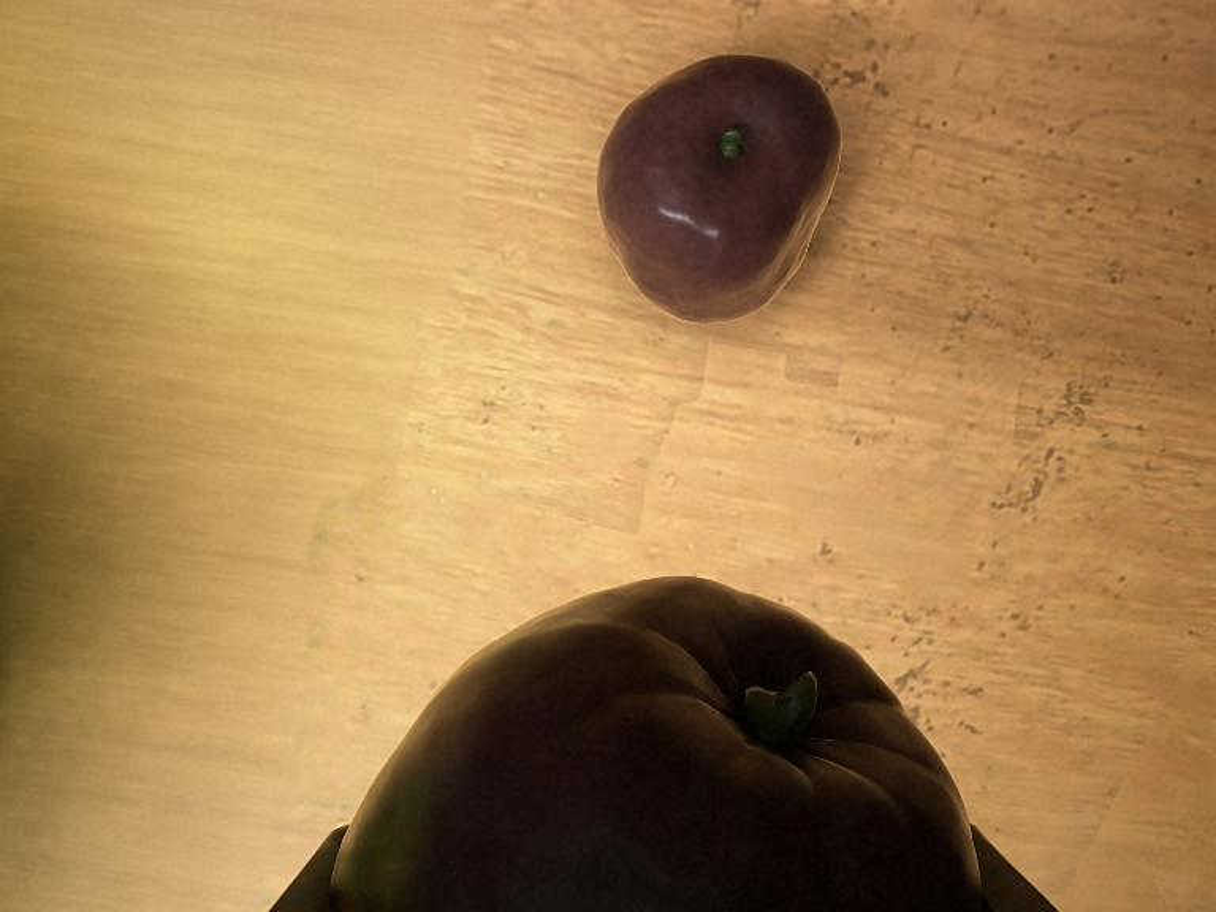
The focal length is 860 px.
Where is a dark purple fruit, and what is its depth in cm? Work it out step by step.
Position in the image: (714, 216)
Edges: (659, 308), (764, 55)
Apparent span = √((764 - 659)² + (308 - 55)²) = 274 px
Physical span ≈ 6.3 cm
Distance = focal length × physical span / apparent span = 860 × 6.3 / 274 = 19.8 cm
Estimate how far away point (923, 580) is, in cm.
24.6
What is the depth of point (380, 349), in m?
0.250
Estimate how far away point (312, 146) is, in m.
0.253
